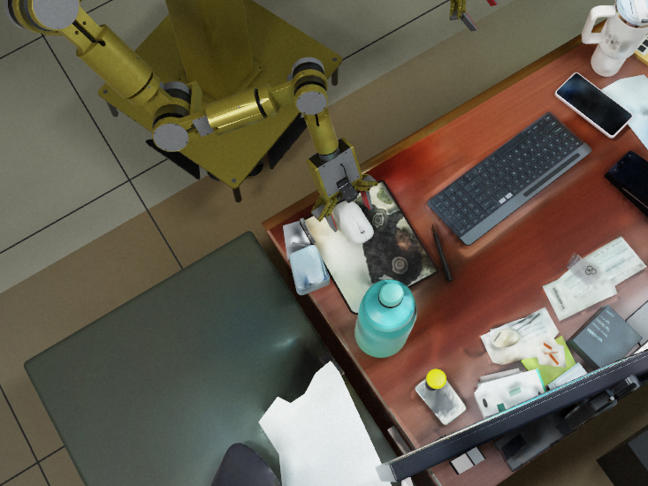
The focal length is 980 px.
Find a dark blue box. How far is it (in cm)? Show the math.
Pixel: (604, 337)
Edge pixels: (583, 360), (624, 319)
Size in the image = √((624 - 583)² + (360 - 319)²) = 58 px
Physical size ≈ 11.5 cm
Distance = focal length × physical size / size in the image = 980 × 11.5 / 58 = 194.3 cm
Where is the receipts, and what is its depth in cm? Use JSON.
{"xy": [615, 255], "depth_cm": 207.4}
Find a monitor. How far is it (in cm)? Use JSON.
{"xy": [541, 415], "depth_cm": 157.6}
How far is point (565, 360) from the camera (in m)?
1.987
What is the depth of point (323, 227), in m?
2.116
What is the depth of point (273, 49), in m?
2.797
